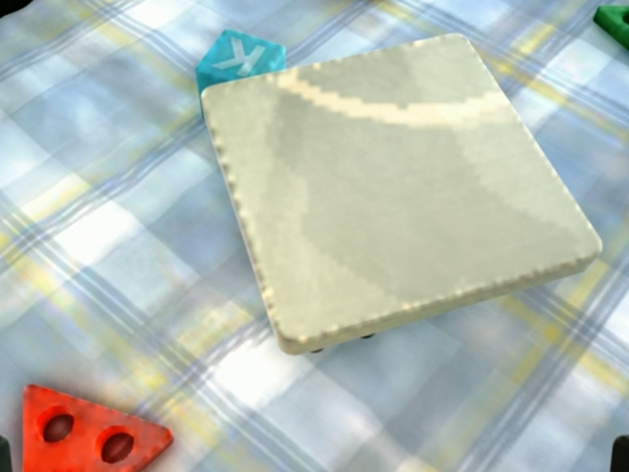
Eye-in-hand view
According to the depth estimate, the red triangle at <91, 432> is 9 inches from the camera.
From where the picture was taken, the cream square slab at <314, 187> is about 9 inches away.
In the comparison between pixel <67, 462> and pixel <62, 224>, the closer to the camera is pixel <67, 462>.
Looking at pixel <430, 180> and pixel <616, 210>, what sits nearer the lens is pixel <430, 180>.
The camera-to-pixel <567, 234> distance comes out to 9 inches.
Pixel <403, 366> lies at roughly 10 inches from the camera.
